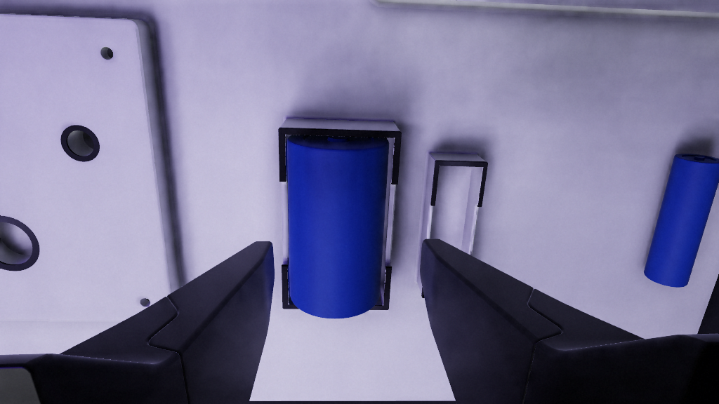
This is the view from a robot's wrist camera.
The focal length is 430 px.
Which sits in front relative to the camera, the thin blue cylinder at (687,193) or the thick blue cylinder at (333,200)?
The thick blue cylinder.
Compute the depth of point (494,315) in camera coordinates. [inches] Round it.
3 inches.
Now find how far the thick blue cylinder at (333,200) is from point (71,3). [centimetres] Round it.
11 centimetres.
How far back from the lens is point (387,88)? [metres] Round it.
0.15 metres.
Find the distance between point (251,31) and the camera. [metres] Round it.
0.14 metres.
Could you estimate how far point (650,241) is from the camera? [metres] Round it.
0.18 metres.
